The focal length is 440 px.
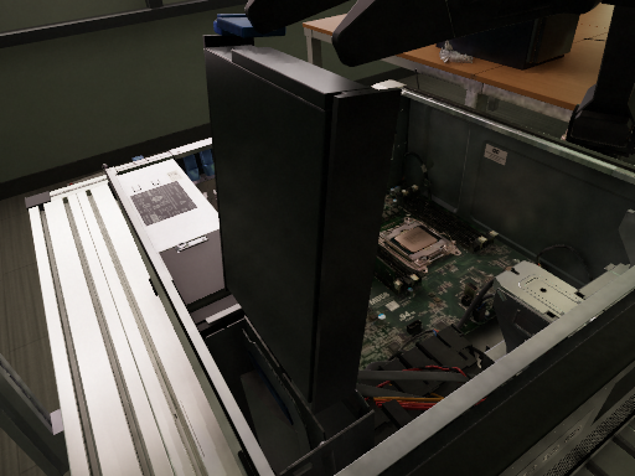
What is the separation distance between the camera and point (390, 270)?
499mm

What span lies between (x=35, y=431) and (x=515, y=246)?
0.58 metres

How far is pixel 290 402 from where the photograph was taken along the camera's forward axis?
25.5cm

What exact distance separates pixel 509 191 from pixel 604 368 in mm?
325

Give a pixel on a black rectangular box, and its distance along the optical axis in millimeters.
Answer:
(314, 140), 140 millimeters

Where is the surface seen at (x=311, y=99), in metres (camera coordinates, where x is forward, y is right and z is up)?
(0.134, -0.002, 0.042)

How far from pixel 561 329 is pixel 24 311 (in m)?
1.93

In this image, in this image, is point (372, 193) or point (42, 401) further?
point (42, 401)

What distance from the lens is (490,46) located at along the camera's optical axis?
52.14 inches

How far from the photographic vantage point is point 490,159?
538 mm

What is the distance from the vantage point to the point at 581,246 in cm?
47.7

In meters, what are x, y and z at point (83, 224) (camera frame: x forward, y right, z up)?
(0.706, -0.377, 0.021)

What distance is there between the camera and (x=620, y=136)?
571mm

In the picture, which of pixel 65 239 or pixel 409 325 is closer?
pixel 409 325

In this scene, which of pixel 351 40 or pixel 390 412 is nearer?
pixel 351 40

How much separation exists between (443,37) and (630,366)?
226 mm

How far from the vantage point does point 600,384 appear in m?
0.24

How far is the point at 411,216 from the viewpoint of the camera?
0.63 metres

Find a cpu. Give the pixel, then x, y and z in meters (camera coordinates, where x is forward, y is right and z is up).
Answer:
(421, 242), at (0.567, 0.134, -0.006)
